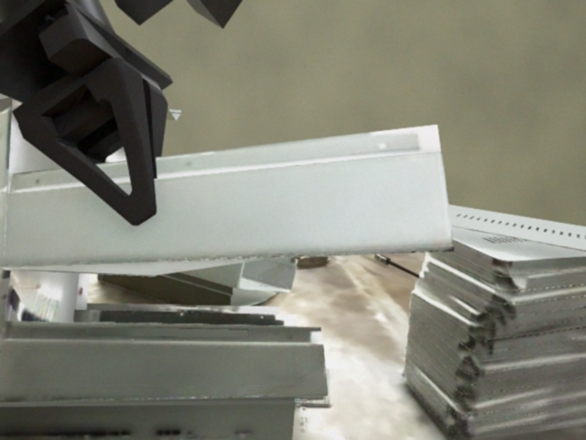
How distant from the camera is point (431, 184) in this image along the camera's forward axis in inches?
7.70

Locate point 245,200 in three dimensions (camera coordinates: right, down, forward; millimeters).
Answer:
(-23, -10, 219)

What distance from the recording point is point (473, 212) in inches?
18.91

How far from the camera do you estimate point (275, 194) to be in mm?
215

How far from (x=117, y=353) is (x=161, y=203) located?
179mm

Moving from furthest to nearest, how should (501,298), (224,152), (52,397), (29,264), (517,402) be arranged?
(517,402)
(501,298)
(52,397)
(29,264)
(224,152)

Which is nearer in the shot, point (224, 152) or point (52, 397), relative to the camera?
point (224, 152)

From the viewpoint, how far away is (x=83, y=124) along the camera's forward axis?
0.764 ft

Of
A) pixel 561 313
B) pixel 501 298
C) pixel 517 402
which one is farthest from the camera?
pixel 517 402

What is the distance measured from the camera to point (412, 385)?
1.673 ft

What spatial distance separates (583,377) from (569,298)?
0.372 feet

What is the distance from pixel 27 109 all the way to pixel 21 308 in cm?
24.5

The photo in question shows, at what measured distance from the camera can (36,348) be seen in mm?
344

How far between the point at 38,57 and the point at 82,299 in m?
0.371

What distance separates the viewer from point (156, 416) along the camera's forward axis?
387 millimetres

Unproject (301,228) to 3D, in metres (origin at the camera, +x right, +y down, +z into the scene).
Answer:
(0.004, 0.004, 0.209)

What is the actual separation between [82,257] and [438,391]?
0.360 meters

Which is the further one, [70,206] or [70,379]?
[70,379]

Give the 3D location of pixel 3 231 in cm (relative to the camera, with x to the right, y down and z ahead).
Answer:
(-16.7, 0.7, 25.7)

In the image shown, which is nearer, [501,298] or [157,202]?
[157,202]

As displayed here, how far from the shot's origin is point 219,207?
222mm

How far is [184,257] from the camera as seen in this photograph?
0.226 m

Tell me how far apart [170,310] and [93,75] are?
1.261 feet
